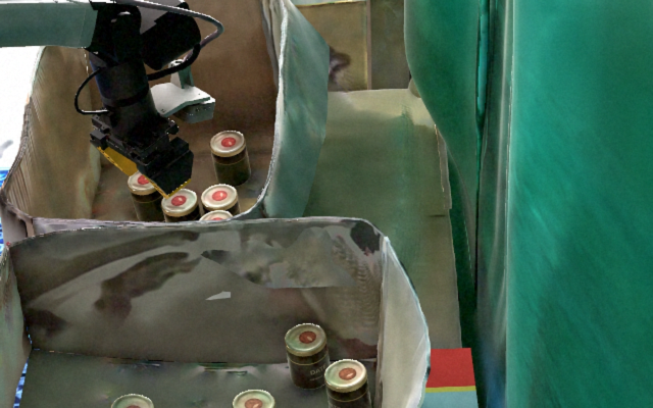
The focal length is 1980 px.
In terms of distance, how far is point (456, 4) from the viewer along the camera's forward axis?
236.0cm

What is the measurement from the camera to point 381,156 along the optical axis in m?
2.743

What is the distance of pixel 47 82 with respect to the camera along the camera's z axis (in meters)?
2.579

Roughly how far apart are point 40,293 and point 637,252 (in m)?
0.956

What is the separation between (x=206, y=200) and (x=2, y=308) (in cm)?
44.5

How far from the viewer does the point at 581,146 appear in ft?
5.094

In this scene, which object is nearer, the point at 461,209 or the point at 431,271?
the point at 431,271

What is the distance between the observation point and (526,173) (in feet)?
5.446

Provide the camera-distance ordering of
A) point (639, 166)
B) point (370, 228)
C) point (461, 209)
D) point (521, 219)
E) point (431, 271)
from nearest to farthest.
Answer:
point (639, 166)
point (521, 219)
point (370, 228)
point (431, 271)
point (461, 209)

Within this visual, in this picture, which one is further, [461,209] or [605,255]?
[461,209]

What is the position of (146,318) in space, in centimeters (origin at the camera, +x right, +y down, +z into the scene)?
(-21.0, 13.4, 230.7)

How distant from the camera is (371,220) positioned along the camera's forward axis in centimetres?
264.4

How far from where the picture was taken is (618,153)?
1.493m

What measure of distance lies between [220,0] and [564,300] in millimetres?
1054

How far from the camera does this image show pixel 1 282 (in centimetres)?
219.6

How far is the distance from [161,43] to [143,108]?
0.078 m

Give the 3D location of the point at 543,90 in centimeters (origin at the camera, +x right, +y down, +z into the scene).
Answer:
(17.3, -9.1, 157.9)

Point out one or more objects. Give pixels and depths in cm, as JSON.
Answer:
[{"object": "jar", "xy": [303, 370], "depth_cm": 228.2}]
